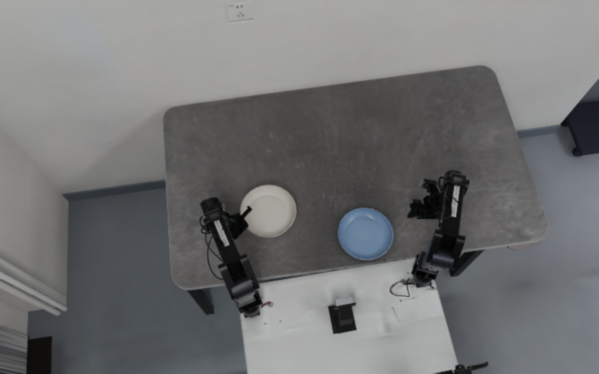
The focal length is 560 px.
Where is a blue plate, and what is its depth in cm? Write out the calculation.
Position in the image: (356, 228)
Edges: (337, 234), (392, 234)
Span in pixels = 392 - 337 = 55 px
Physical span ~ 19.8 cm
Depth = focal length * physical span / span in pixels = 560 * 19.8 / 55 = 201.6 cm
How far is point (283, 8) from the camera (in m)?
1.845
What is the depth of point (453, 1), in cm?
194.5
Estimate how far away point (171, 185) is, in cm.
210.6
